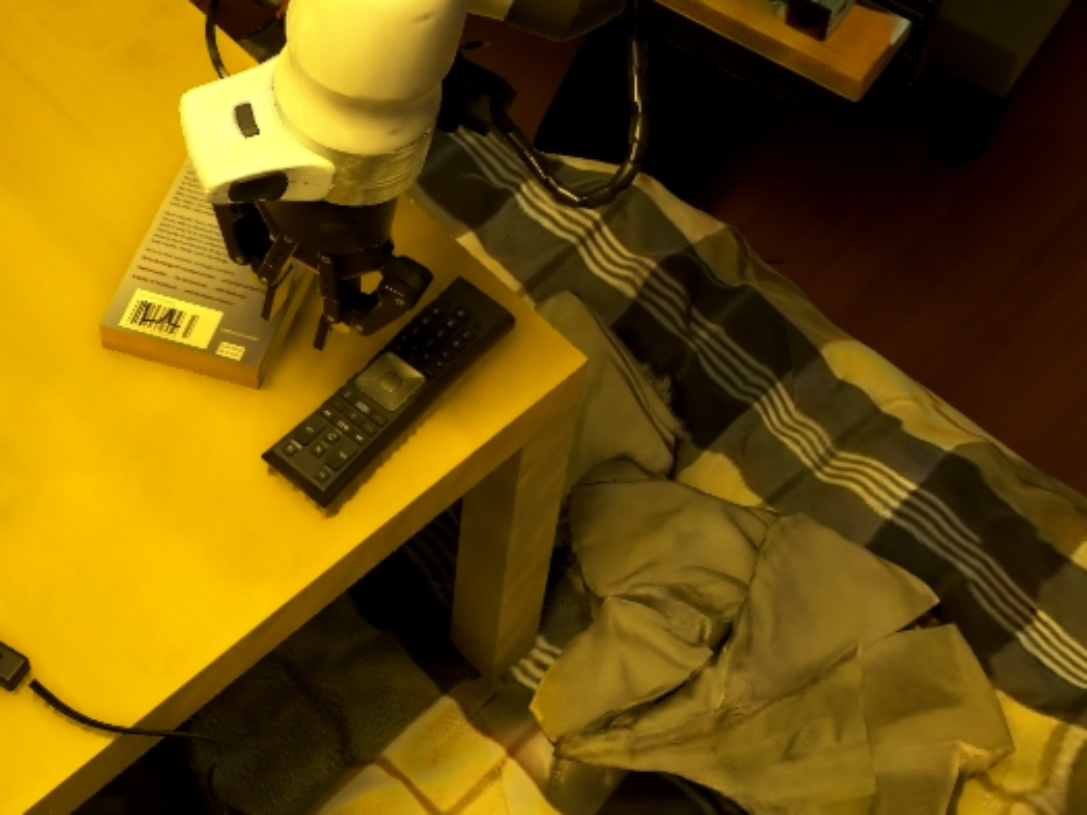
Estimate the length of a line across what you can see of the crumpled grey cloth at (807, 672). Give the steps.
Real span ≈ 33.3 cm
Endpoints: (591, 610), (1010, 730)
Span in pixels = √((1010 - 591)² + (730 - 610)²) = 436 px
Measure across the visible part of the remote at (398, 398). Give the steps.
Real span ≈ 4.8 cm
Endpoints: (365, 363), (418, 418)
Span in pixels = √((418 - 365)² + (418 - 363)²) = 76 px
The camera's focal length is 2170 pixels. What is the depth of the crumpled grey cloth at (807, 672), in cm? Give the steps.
Depth = focal length · real span / span in pixels = 2170 · 33.3 / 436 = 165.7 cm
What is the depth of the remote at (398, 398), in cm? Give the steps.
Depth = focal length · real span / span in pixels = 2170 · 4.8 / 76 = 137.1 cm
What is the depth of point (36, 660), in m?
1.27
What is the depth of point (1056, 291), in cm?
271.7
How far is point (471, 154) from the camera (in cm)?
196.9
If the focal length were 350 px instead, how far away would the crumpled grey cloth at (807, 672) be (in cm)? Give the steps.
Depth = focal length · real span / span in pixels = 350 · 33.3 / 436 = 26.7 cm
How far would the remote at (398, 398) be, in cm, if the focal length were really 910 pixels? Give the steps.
Depth = focal length · real span / span in pixels = 910 · 4.8 / 76 = 57.5 cm
